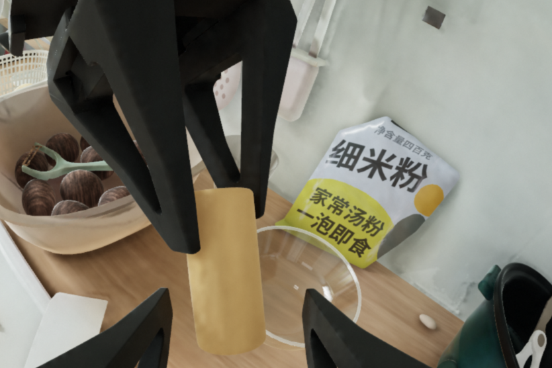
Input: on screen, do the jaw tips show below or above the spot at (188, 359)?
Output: The jaw tips appear above the spot at (188, 359) in the image.
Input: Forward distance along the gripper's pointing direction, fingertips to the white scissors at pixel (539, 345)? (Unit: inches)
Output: It's 0.5 in.
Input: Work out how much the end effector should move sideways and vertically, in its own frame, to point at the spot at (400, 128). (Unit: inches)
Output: The gripper should go 6.6 in right and 1.0 in up.
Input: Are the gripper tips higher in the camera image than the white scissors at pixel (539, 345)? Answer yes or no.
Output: Yes.
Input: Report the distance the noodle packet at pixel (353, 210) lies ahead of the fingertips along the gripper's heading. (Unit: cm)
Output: Close to 20.8 cm.
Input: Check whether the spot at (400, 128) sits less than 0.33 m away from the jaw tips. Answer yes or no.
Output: Yes
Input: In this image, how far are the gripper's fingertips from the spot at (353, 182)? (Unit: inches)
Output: Around 9.9 in, I'd say.
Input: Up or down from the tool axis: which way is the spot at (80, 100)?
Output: In gripper coordinates, the vertical direction toward the spot at (80, 100) is up.
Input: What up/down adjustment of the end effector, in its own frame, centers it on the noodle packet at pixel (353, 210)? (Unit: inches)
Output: Go 2.8 in down.
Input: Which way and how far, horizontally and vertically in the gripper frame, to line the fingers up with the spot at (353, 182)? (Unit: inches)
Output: In the gripper frame, pointing the fingers straight at the spot at (353, 182) calls for a shift of 4.9 in right and 1.6 in down.
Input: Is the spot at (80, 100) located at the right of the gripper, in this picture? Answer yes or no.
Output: No
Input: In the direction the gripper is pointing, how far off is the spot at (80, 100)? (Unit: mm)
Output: About 15 mm.
